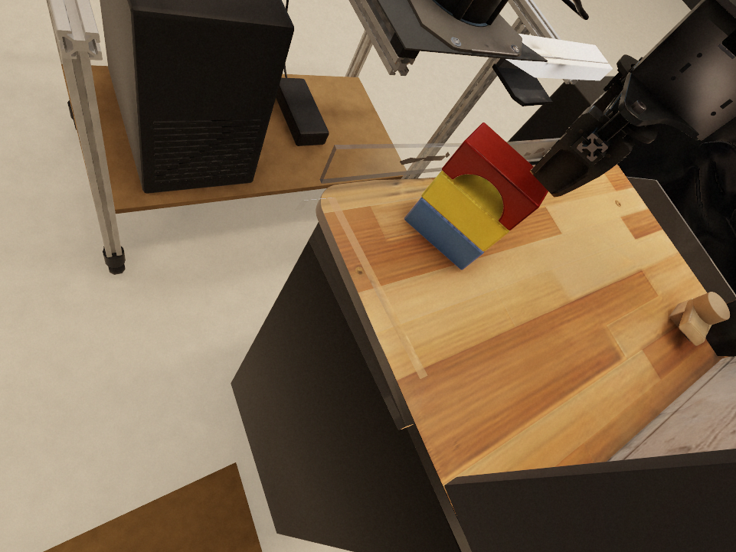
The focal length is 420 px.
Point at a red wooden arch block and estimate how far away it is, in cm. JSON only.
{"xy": [508, 177], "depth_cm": 25.3}
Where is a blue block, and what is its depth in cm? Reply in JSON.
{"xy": [421, 221], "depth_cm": 31.0}
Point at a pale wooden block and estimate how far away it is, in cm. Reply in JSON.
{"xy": [698, 325], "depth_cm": 37.7}
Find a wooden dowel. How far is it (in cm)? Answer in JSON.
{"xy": [713, 303], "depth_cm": 37.8}
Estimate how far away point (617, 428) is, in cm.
31.5
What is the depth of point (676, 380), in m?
0.371
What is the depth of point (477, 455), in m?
0.256
